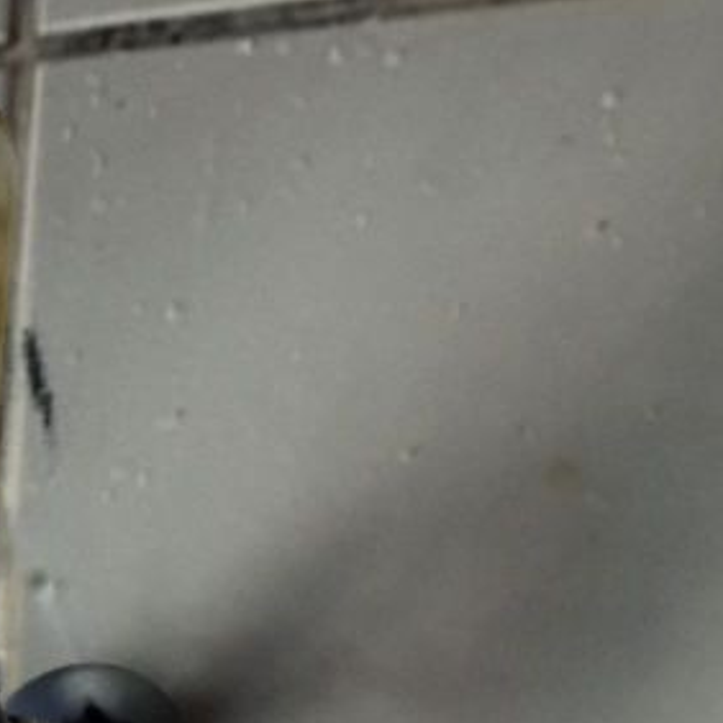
**Question:** camera to the point at (560, 578) distance pls
**Answer:** 12.6 in

**Question:** Tell me how far it is between the point at (378, 624) and the point at (60, 44).
**Answer:** 6.2 in

**Question:** How far into the scene is the point at (378, 624), counting from the camera?
**Answer:** 12.8 in

**Question:** does the point at (162, 426) exceed 30 in in distance from the camera
**Answer:** no

**Question:** What's the depth of the point at (324, 160) in this frame?
**Answer:** 14.1 in

**Question:** How far back from the lens is the point at (501, 462)?
**Answer:** 13.0 in

**Question:** is the camera less than 20 in away from the point at (60, 44)
**Answer:** yes

